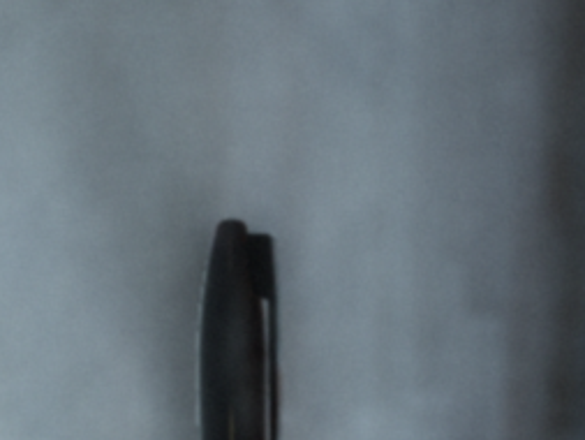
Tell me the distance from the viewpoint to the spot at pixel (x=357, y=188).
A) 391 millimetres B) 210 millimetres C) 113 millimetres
C
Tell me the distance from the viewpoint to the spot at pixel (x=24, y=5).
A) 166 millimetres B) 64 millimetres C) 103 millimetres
C
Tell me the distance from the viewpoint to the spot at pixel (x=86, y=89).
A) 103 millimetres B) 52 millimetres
A
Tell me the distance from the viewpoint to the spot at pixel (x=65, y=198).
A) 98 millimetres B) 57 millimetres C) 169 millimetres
A
